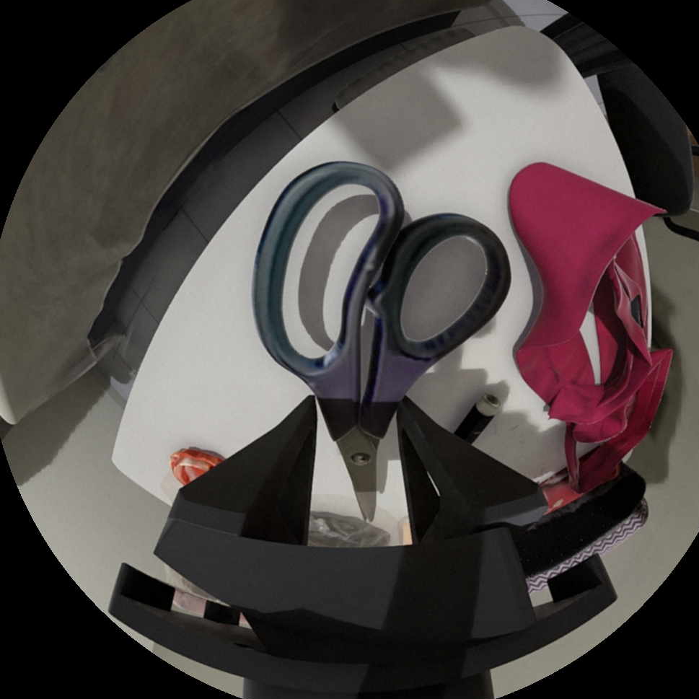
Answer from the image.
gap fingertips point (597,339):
170 mm
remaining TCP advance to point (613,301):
22 mm
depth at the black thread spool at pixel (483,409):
144 mm
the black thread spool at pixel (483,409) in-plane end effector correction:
Right 75 mm, then down 24 mm
